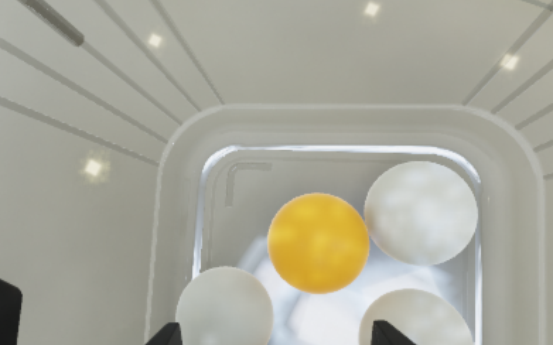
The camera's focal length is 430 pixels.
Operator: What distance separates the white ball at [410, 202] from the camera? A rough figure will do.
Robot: roughly 15 cm
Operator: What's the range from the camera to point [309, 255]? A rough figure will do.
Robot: roughly 16 cm
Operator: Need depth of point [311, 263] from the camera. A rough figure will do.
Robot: roughly 16 cm
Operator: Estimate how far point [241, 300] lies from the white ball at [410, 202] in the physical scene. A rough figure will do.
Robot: roughly 7 cm
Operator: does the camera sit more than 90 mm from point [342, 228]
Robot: yes
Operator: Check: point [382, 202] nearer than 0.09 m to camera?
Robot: no
